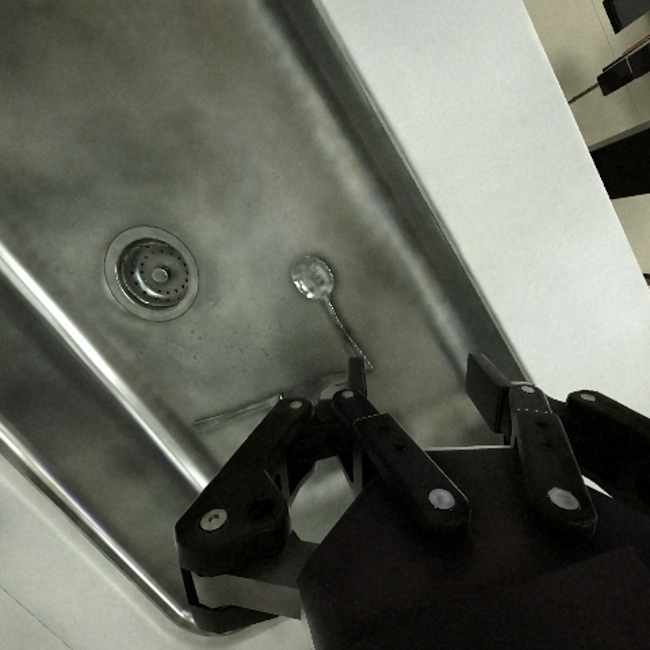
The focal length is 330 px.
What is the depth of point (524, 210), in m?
0.222
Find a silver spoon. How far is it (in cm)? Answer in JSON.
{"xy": [304, 270], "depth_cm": 36.4}
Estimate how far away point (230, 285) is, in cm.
38.5
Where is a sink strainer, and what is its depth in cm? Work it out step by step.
Location: (168, 274)
Edge pixels: (155, 242), (155, 305)
Size in pixels = 305 - 242 = 63 px
Actual size ≈ 7.7 cm
Distance from the camera = focal length * actual size / size in pixels = 330 * 7.7 / 63 = 40.3 cm
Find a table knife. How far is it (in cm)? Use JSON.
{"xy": [267, 402], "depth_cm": 41.2}
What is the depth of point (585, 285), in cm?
23.3
